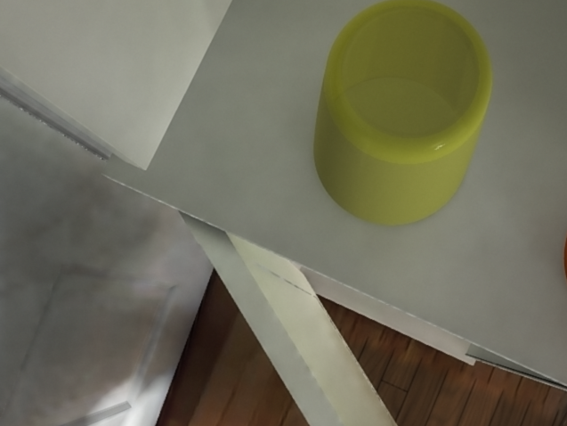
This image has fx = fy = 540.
Before the grasp: does the yellow plastic cup @ 400,73 fit within a 10 centimetres grip aperture? Format: JSON -> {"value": true}
